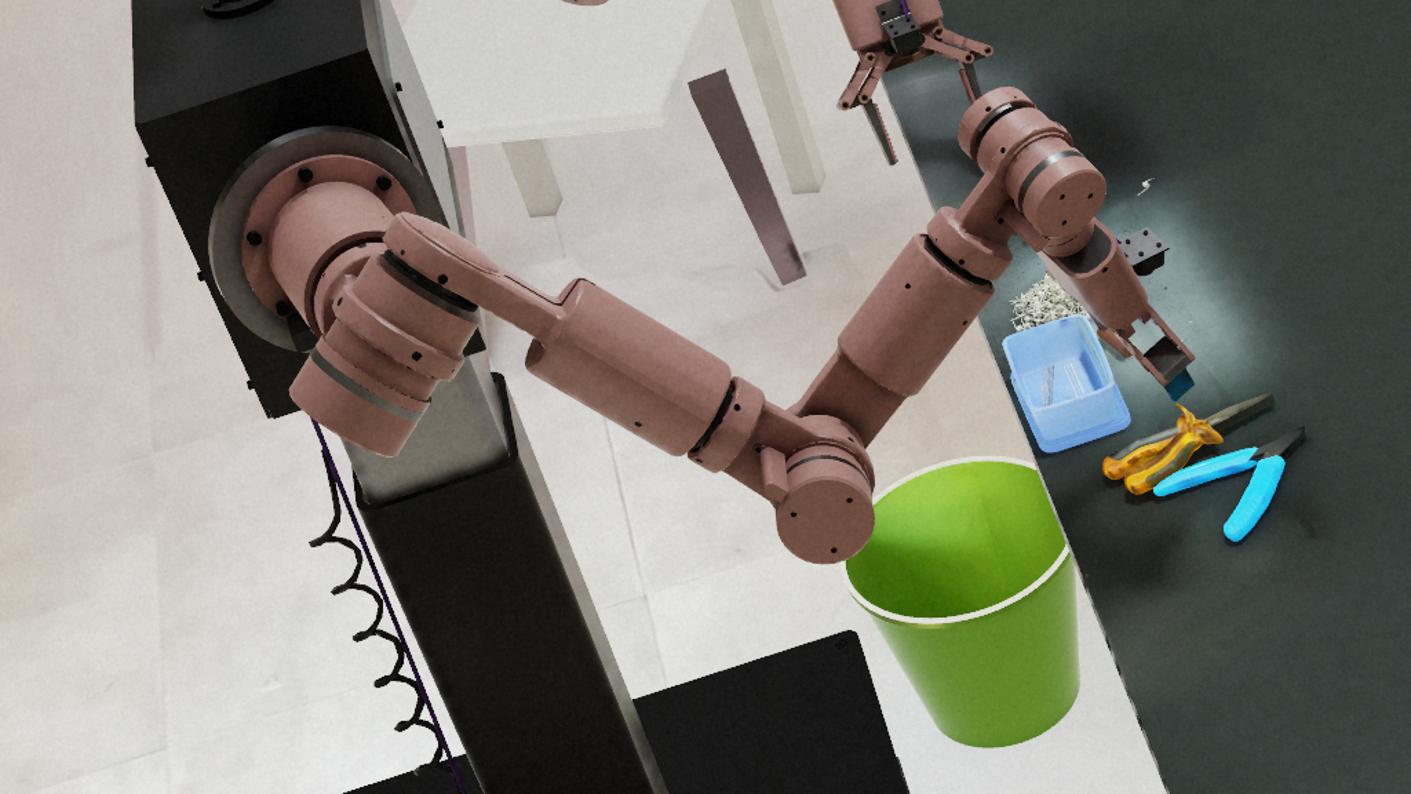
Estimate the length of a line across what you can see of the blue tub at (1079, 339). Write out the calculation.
Actual span ≈ 7.4 cm
Opposite edges: (1020, 391), (1107, 362)
Span in the image = √((1107 - 1020)² + (391 - 362)²) = 92 px
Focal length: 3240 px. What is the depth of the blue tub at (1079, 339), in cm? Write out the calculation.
Distance = focal length × actual span / span in the image = 3240 × 7.4 / 92 = 260.6 cm
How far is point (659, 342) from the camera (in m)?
2.143
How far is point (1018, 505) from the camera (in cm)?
356.4
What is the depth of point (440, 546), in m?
2.680
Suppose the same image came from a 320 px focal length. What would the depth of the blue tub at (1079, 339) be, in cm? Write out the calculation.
Distance = focal length × actual span / span in the image = 320 × 7.4 / 92 = 25.7 cm
